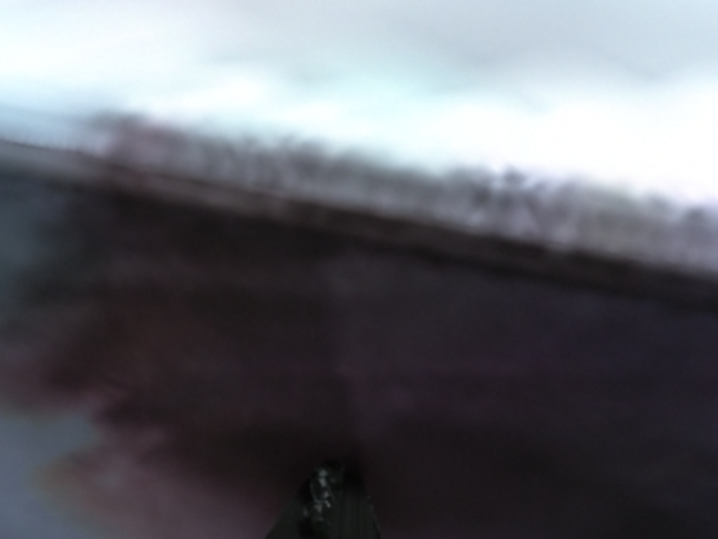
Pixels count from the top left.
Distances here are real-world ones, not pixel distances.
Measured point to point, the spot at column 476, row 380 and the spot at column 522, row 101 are 0.029 meters apart.
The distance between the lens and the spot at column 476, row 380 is 0.081 meters.
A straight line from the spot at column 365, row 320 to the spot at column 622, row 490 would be 0.035 meters long.
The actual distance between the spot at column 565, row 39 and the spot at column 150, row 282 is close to 0.055 meters.
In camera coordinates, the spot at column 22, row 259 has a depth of 0.086 meters.
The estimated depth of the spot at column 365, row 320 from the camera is 0.079 meters.
